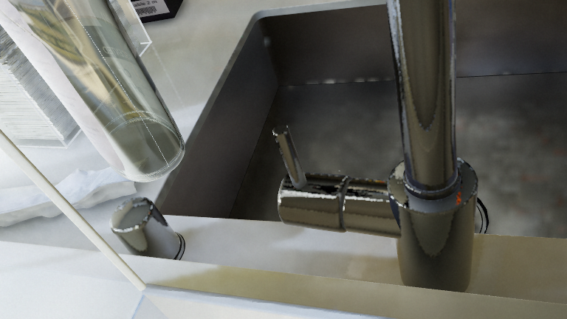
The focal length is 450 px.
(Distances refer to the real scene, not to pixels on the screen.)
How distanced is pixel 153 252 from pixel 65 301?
111 mm

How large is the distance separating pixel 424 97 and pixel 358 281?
0.11m

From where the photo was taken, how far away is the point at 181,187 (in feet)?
1.75

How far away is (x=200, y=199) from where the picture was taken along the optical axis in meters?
0.57

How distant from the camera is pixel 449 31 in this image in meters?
0.19

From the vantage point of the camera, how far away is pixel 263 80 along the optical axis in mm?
774

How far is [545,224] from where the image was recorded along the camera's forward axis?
52.9 cm

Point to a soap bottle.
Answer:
(57, 46)

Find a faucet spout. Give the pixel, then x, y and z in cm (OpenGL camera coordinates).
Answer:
(434, 143), at (7.8, 0.8, -22.9)

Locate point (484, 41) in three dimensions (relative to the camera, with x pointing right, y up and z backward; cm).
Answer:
(30.6, 17.9, -68.0)

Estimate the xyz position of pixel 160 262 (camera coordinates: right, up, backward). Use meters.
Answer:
(-0.080, -0.067, -0.290)

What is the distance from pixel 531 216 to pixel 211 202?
1.317 feet

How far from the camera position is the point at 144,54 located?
2.361 ft

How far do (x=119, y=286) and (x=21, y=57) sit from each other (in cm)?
38.0

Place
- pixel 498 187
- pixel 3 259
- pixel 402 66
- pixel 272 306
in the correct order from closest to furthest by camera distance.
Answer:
pixel 402 66 → pixel 272 306 → pixel 3 259 → pixel 498 187

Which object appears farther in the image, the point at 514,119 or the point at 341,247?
the point at 514,119

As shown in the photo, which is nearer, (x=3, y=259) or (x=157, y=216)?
(x=3, y=259)

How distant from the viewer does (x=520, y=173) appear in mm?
586

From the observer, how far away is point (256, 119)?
0.74m
